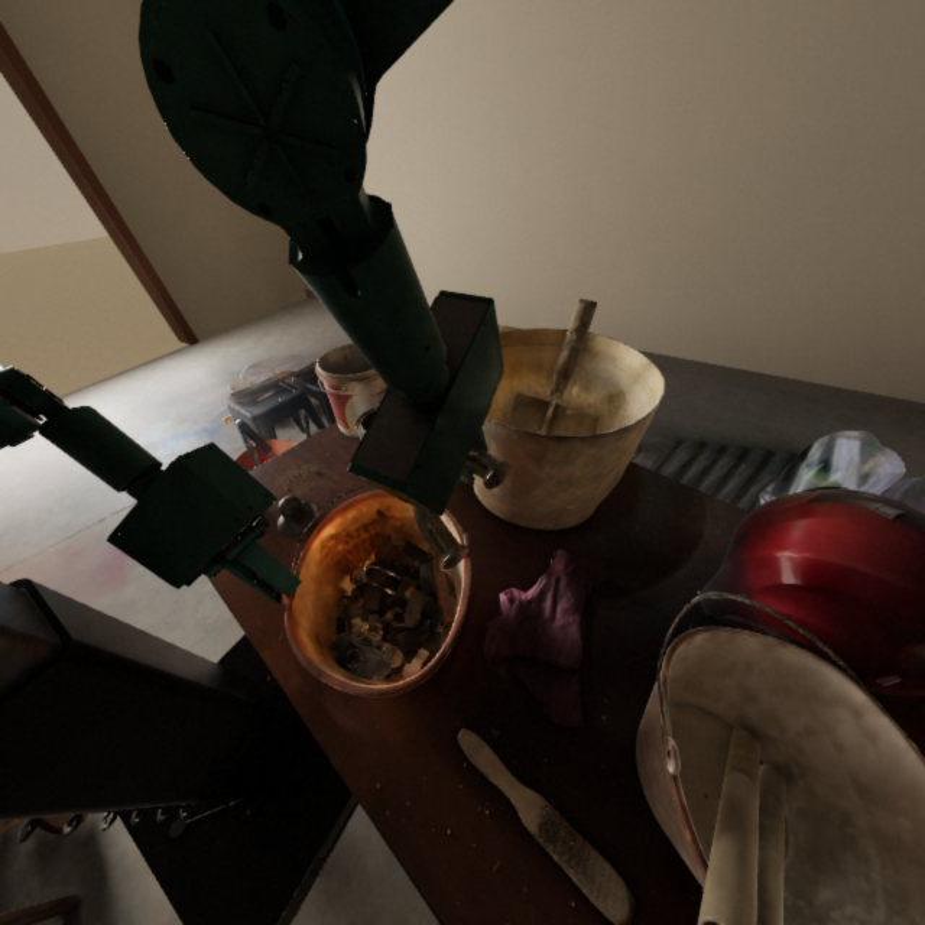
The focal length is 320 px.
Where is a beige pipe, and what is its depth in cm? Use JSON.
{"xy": [723, 906], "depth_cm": 19.0}
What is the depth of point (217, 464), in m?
0.32
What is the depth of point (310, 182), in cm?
9.8
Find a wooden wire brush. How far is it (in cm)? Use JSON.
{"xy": [591, 879], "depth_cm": 32.9}
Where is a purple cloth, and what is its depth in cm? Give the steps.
Location: (544, 639)
Edge pixels: (481, 637), (580, 638)
Apparent size = √((580 - 481)² + (638 - 637)²) = 99 px
True size ≈ 14.8 cm
Distance = focal length × true size / apparent size = 320 × 14.8 / 99 = 47.8 cm
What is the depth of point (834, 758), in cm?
32.6
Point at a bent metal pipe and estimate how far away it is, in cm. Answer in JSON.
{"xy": [437, 541], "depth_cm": 35.6}
